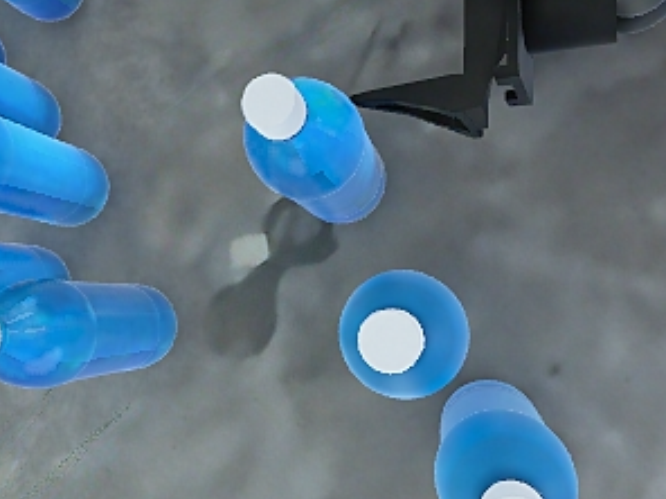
the blue bottle at (349, 162) distance from lens (m): 0.422
the spot at (84, 336) depth estimate (m): 0.451
camera range to the spot at (147, 324) (m): 0.550
the spot at (25, 104) minus the spot at (444, 372) depth (m): 0.210
point-to-point distance the blue bottle at (349, 162)–the spot at (147, 324) (m): 0.237
camera depth of the spot at (478, 1) (m): 0.367
depth to the spot at (250, 88) (m): 0.356
camera range to the spot at (523, 55) (m): 0.375
